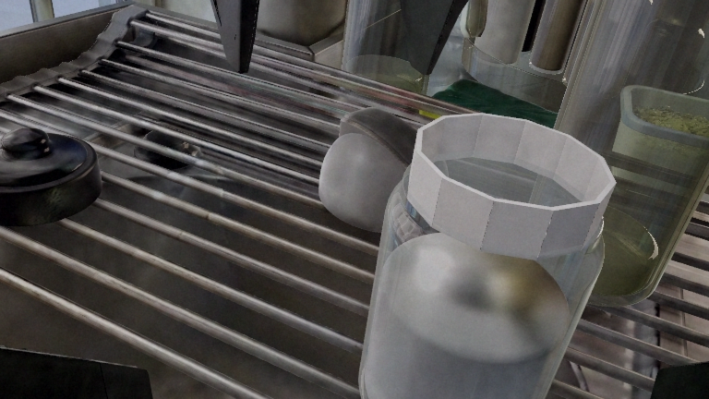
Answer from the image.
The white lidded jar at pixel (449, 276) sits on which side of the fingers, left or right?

right

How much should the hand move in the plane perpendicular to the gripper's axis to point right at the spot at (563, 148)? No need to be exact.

6 centimetres right, 1 centimetre up

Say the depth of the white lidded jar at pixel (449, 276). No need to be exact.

15 centimetres

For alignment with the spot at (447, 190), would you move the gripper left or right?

right

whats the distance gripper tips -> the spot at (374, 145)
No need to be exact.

20 centimetres

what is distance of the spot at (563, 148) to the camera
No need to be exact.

17 centimetres

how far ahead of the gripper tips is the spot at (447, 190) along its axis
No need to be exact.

5 centimetres

